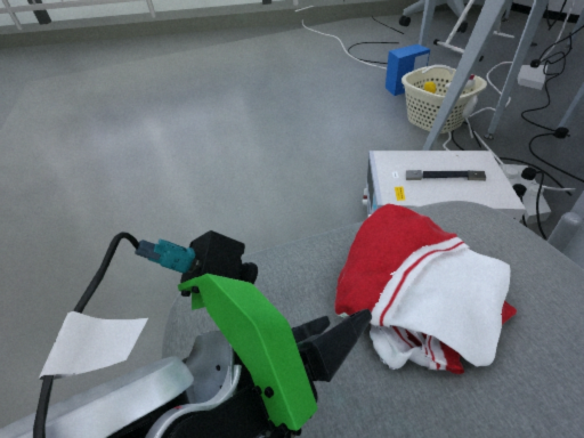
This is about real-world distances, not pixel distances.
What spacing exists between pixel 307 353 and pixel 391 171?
794 millimetres

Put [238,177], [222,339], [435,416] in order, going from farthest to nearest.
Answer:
1. [238,177]
2. [435,416]
3. [222,339]

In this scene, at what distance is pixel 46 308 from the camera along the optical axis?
0.91 metres

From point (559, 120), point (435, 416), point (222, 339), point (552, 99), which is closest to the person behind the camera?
point (222, 339)

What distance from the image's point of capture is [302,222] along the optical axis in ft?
3.48

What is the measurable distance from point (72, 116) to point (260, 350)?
2.02m

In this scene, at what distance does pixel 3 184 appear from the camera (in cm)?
135.9

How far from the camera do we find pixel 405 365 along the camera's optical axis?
343 mm

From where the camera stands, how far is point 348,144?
4.465 feet

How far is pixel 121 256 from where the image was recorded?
1.02 meters

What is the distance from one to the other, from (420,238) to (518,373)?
15.3 cm

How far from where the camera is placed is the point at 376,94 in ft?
5.44

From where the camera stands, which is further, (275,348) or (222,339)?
(222,339)

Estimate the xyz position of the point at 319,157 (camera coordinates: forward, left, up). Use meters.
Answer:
(1.309, -0.105, 0.230)

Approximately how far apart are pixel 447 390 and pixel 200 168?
3.848ft

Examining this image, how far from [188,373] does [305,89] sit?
1754 millimetres

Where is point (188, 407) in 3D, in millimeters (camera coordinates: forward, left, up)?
(158, 47, -86)

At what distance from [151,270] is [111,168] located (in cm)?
62.3

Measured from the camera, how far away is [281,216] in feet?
3.58

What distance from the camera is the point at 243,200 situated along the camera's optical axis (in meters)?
1.17

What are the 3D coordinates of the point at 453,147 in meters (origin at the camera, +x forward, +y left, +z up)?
(1.285, -0.596, 0.263)

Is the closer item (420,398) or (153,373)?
(153,373)

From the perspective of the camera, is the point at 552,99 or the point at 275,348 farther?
the point at 552,99
